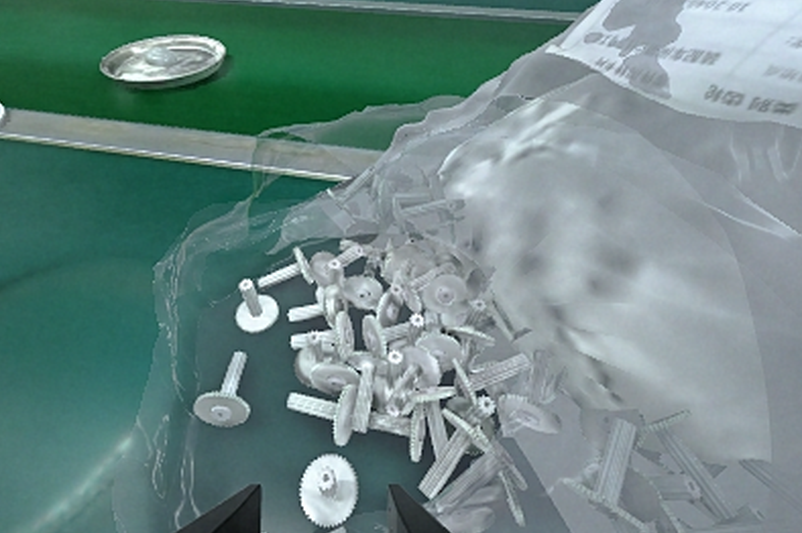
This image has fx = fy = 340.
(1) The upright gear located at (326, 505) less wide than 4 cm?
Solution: yes
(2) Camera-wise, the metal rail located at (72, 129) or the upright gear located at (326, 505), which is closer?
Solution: the upright gear
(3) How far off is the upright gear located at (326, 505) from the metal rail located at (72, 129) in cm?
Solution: 33.8 cm
